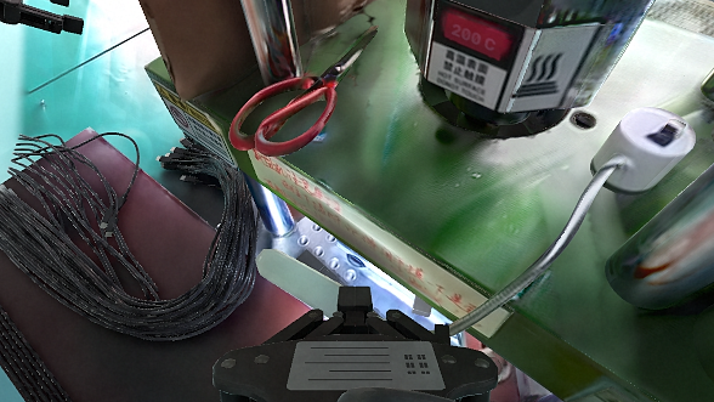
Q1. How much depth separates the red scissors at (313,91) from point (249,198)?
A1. Approx. 0.218 m

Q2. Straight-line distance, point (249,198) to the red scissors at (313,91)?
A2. Approx. 0.251 m

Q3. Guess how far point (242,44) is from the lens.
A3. Approx. 0.285 m

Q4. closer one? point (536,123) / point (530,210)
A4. Point (530,210)

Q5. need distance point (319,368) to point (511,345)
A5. Approx. 0.147 m

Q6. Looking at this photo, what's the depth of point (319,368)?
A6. Approx. 0.124 m

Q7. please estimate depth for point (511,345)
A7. Approx. 0.228 m

